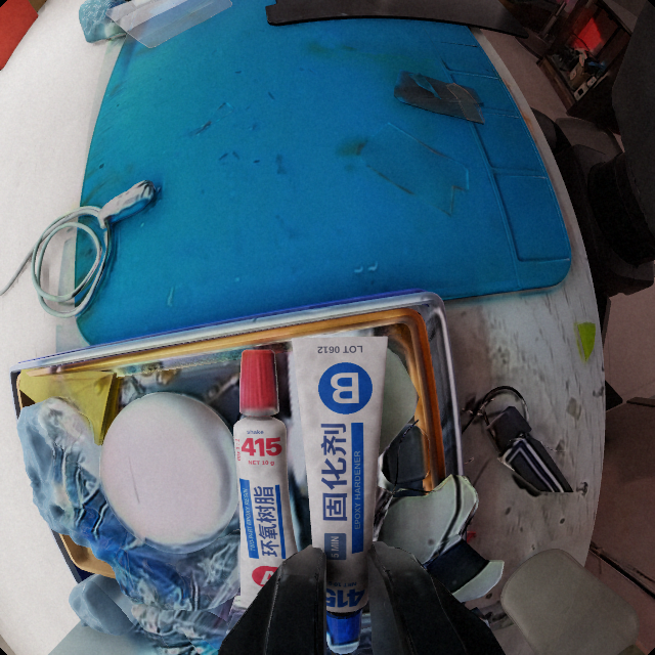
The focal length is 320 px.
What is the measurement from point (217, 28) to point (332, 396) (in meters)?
0.186

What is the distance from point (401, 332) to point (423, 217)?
4.1cm

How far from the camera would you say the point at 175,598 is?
0.069 metres

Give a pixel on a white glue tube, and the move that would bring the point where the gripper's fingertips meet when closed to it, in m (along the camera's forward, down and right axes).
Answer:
(347, 379), offset (0.003, -0.046, 0.001)

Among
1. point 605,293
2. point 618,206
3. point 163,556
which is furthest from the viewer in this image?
point 605,293

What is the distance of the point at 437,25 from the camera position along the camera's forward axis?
10.5 centimetres

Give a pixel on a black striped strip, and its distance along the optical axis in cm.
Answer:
(530,453), 9.3 cm

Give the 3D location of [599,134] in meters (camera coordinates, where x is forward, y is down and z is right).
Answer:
(0.949, -0.969, 1.365)

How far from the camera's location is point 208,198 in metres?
0.099

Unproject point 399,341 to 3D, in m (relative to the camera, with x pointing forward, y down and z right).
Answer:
(0.090, 0.004, 0.021)

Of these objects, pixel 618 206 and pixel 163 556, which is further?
pixel 618 206

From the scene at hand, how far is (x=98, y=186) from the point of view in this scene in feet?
0.328

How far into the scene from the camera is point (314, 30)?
105 mm

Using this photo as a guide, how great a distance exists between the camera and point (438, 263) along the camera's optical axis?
0.320 ft

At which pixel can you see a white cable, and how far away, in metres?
[115,208], 0.093 metres

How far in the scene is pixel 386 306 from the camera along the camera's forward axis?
0.082 m

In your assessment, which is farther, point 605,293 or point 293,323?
point 605,293

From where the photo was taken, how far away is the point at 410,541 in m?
0.076

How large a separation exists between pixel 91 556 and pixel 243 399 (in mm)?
115

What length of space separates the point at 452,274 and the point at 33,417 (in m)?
0.153
